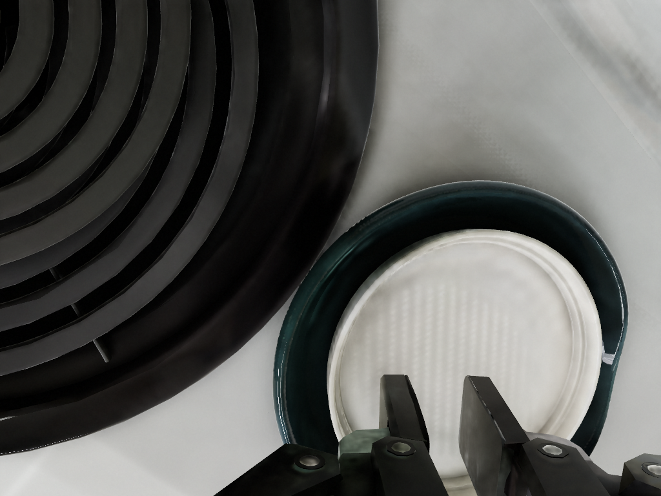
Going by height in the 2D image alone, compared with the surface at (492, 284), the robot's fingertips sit lower.
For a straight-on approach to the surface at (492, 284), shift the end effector 0.027 meters right and 0.023 meters up.
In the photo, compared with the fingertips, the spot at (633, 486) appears lower.
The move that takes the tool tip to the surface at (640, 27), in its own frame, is 0.080 meters right, 0.107 meters up and 0.070 meters forward.
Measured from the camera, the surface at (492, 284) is 0.206 meters away.
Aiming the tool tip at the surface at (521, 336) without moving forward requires 0.039 meters right and 0.003 meters up.
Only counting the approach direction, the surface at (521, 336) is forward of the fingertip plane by 0.047 meters.
